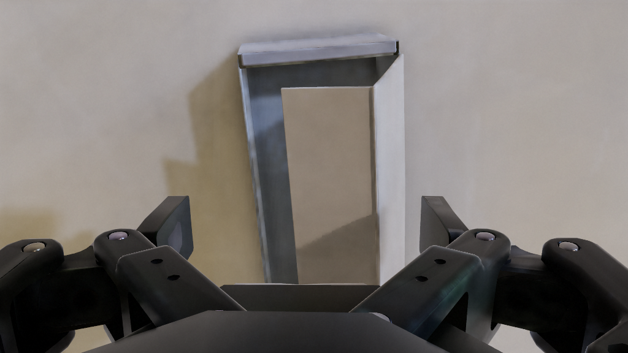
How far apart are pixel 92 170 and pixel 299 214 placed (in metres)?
0.158

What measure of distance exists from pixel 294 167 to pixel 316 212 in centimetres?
2.0

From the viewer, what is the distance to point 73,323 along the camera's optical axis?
11.9 cm

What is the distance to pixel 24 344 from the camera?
117mm

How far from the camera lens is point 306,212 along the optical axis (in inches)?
7.35

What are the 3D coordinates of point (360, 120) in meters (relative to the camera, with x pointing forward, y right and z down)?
(0.166, 0.016, -0.019)

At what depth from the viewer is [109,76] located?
0.869 feet

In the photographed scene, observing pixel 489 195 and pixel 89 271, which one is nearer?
pixel 89 271

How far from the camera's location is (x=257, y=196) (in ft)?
0.804

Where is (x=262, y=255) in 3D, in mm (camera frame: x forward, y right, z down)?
(256, -27, 42)

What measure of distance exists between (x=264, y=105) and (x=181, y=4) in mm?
69

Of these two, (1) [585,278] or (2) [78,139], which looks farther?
(2) [78,139]

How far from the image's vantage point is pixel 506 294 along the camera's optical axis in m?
0.119

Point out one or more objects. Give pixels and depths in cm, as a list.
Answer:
- small box (319, 125): 17.2 cm

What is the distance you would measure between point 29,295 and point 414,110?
0.228 meters

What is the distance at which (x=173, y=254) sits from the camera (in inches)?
4.02

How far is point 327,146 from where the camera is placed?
17.4cm

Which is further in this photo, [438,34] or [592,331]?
[438,34]
